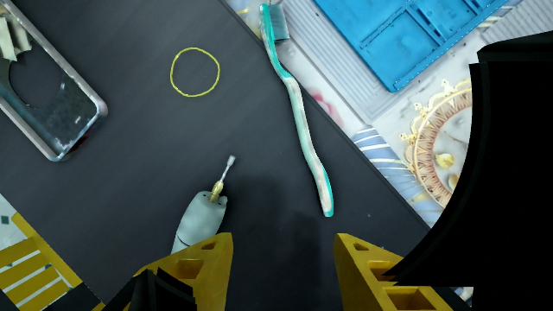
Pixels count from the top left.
Pixel (11, 9) closer than 200 millimetres to the fingertips?
Options: No | Yes
Answer:
No
What is the lateral distance, with direction, from the gripper tips to pixel (264, 269)?
Answer:
Left 14 millimetres
Would you say pixel (333, 135) is left or right of the gripper?
Options: right | left
Answer:
right
How far away along the pointing direction is pixel (264, 269) from the gripper fingertips?
Options: 27 millimetres | 13 millimetres | 56 millimetres | 6 millimetres
Answer:
56 millimetres
How far does the arm still need to advance before the fingertips are even with pixel (333, 135)?
Options: 52 millimetres | 107 millimetres | 25 millimetres | 12 millimetres
Answer:
107 millimetres
